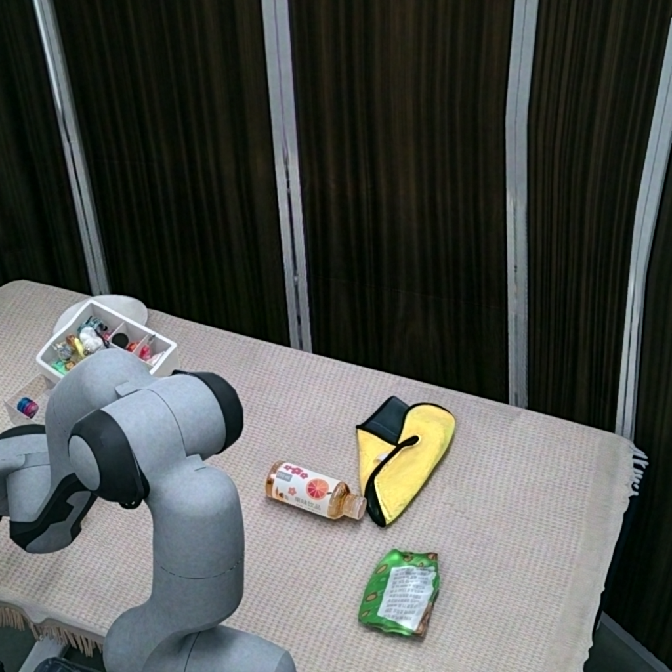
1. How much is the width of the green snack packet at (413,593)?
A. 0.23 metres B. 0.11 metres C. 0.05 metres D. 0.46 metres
B.
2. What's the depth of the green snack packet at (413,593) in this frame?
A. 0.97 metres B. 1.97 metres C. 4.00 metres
B.
